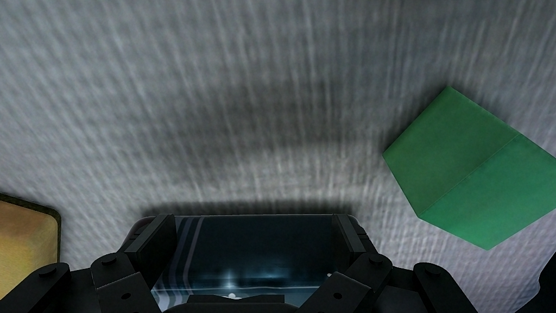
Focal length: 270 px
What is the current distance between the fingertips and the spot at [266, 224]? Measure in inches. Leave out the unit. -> 1.0
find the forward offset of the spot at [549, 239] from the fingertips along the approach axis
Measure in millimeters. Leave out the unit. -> 49
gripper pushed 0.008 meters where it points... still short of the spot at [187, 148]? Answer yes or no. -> Yes
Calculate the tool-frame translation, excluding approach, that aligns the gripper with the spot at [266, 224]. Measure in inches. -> right: 0.2; down: 0.5
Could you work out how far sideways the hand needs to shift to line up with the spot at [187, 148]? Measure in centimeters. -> left: 4.1
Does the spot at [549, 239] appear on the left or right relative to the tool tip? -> right
